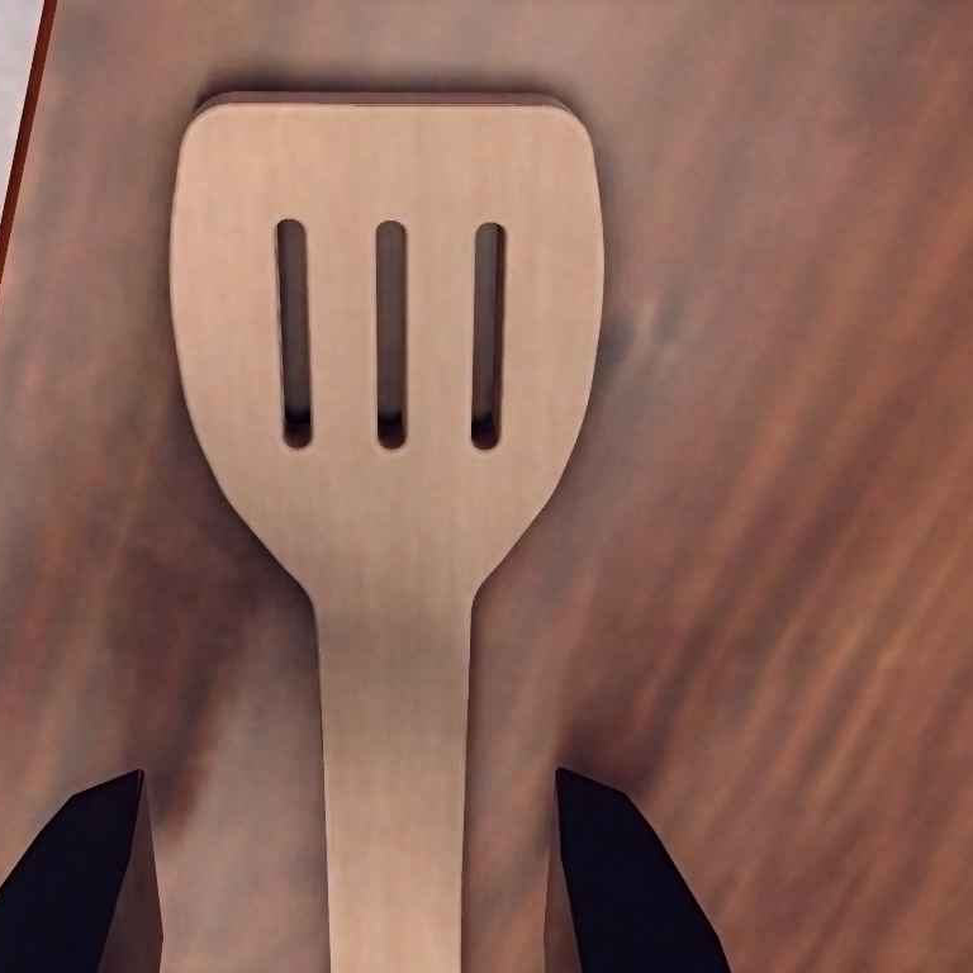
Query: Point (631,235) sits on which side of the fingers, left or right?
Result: Right
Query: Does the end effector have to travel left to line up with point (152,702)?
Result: Yes
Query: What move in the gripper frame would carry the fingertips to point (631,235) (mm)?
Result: Right 30 mm, up 73 mm and forward 9 mm
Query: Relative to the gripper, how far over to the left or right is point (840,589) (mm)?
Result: Right 57 mm
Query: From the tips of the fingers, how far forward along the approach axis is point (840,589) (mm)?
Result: 9 mm
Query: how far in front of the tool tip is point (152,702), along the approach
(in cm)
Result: 1.0 cm
